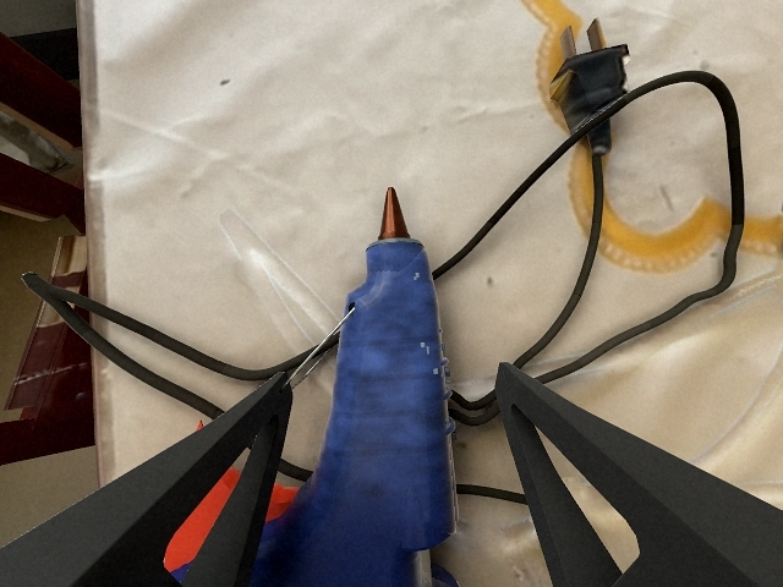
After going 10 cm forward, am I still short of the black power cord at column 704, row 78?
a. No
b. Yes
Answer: a.
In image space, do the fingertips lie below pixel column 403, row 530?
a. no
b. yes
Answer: a.
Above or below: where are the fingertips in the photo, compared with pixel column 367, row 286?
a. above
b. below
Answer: b.
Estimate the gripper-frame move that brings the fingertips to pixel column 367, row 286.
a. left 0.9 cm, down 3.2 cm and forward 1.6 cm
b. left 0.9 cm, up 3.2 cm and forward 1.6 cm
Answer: b.
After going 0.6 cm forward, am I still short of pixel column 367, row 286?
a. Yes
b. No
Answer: a.
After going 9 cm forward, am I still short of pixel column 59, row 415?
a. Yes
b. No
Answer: a.
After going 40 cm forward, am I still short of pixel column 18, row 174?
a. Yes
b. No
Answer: b.
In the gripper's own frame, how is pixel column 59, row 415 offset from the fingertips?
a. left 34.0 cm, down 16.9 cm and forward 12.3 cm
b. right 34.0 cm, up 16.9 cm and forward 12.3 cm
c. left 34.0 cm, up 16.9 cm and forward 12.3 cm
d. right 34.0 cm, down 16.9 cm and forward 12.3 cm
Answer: a.
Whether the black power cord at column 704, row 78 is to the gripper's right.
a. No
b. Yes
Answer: b.
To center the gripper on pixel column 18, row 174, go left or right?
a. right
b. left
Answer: b.
